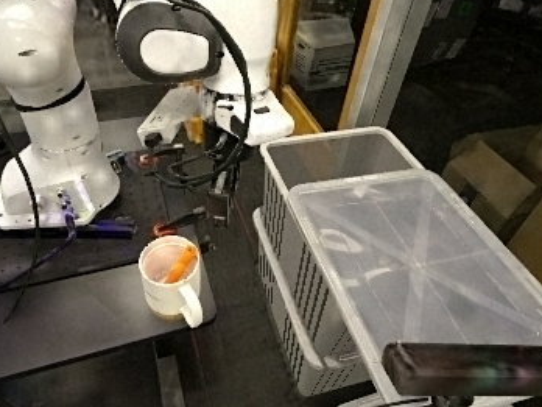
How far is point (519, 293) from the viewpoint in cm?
91.5

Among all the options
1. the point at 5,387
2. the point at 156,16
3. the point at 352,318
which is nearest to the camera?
the point at 156,16

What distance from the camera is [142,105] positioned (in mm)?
2323

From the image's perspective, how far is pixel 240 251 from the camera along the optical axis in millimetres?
1682

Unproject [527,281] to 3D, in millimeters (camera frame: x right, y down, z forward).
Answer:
(541, 160, 927)

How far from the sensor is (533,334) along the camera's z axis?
851 mm

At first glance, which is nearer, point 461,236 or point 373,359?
point 373,359

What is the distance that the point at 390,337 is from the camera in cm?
80.1

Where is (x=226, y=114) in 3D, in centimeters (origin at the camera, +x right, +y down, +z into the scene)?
(-5.4, -10.6, 46.1)

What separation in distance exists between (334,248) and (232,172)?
1.489ft

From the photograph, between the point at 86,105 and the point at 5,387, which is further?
the point at 5,387

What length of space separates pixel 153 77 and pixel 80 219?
1.287 feet

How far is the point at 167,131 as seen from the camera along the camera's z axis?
46.0 centimetres

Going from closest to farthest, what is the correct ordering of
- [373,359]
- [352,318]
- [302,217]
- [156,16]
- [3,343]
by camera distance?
[156,16] < [3,343] < [373,359] < [352,318] < [302,217]

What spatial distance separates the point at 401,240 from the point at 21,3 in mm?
877

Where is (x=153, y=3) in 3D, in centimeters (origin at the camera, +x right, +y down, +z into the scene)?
(-11.8, -19.9, 37.6)

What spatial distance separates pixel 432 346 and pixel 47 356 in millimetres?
523

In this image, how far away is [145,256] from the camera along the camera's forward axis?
605 mm

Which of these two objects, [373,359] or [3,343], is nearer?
[3,343]

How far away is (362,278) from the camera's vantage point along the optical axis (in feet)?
2.921

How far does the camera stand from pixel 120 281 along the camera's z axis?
685 mm

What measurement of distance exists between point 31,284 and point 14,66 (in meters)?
0.381

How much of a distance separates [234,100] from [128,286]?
0.397m
